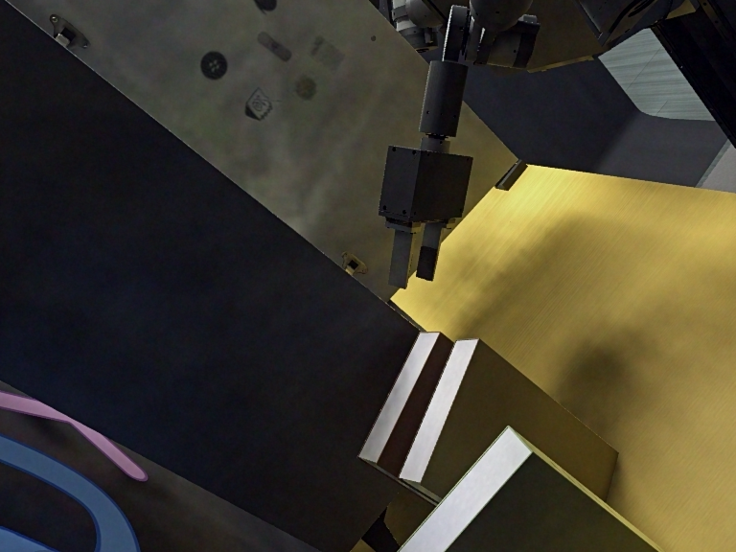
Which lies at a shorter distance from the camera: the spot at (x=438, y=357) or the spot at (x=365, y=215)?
spot at (x=438, y=357)
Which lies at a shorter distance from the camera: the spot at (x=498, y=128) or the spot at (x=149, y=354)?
spot at (x=149, y=354)
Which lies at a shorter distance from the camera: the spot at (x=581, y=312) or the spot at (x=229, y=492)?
spot at (x=229, y=492)
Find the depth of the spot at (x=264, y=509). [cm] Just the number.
73.9
